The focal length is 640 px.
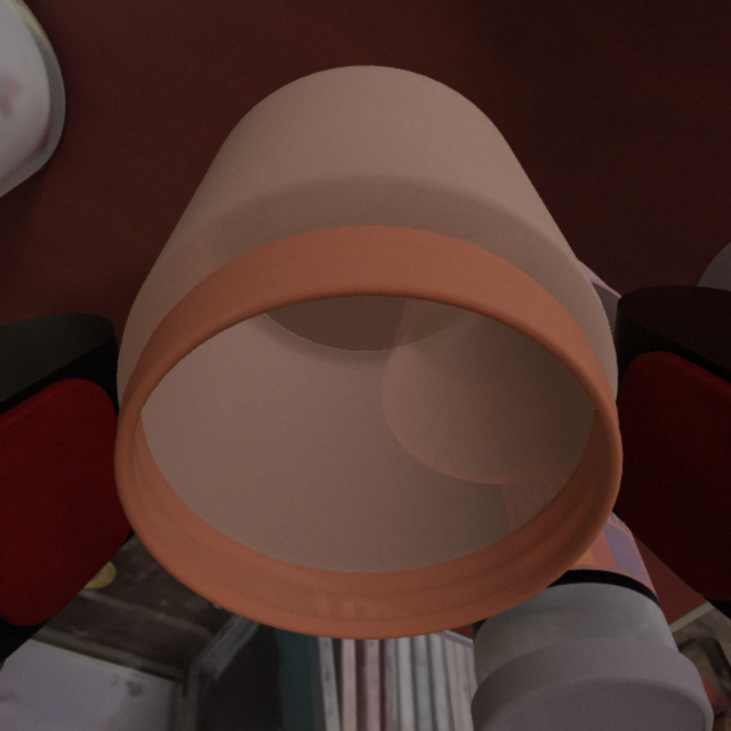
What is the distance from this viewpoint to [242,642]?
1408mm

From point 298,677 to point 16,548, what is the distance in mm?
1194

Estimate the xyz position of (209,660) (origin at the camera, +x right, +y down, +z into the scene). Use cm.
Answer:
(-37.3, 70.6, 153.0)

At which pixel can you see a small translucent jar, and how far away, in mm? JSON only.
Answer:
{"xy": [275, 441], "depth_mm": 160}

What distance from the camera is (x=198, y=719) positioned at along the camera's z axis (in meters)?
1.471

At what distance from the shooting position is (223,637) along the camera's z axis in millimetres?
1499

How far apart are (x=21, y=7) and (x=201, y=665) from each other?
1.602 m

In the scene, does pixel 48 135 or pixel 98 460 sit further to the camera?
pixel 48 135

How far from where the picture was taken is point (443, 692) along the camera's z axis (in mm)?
1114

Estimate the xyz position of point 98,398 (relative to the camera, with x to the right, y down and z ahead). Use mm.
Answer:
(-44, 5, 104)

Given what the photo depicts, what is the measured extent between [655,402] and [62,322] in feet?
0.338

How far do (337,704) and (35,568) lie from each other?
106.1cm

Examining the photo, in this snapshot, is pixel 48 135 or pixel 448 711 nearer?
pixel 48 135

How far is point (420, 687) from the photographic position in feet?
3.662

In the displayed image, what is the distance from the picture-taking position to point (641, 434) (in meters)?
0.104

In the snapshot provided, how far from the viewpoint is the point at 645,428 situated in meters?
0.103

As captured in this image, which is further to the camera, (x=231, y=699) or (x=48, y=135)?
(x=231, y=699)

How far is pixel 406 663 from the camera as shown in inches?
45.34
